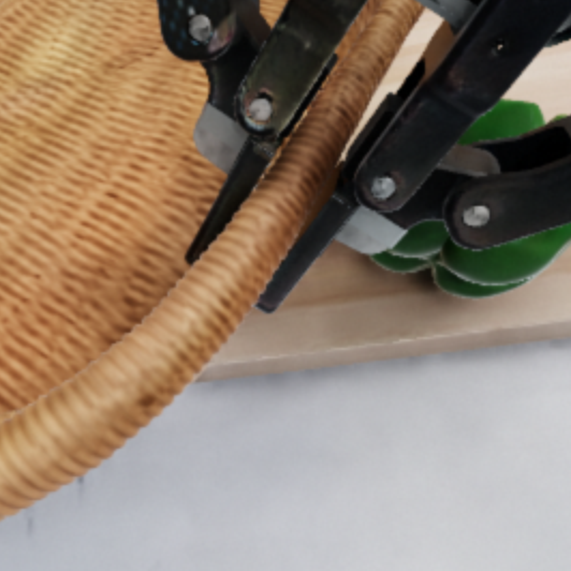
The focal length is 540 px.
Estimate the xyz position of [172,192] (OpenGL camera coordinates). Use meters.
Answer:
(-0.047, 0.035, -0.209)

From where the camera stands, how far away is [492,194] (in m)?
0.114

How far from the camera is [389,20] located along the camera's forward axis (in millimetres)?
151

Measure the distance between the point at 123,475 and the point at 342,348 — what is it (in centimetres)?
10.2

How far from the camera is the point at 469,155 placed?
0.125m

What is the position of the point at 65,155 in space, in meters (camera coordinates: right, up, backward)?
(-0.095, 0.054, -0.221)

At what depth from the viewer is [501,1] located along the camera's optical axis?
9.4cm

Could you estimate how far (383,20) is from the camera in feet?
0.496

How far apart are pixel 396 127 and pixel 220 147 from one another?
1.50 inches

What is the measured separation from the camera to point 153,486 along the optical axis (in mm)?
207

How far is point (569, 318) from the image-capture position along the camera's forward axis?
8.71 inches

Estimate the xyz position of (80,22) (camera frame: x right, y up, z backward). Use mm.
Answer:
(-107, 130, -269)

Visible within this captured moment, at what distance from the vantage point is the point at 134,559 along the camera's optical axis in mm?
193

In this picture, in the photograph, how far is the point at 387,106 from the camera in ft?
0.386
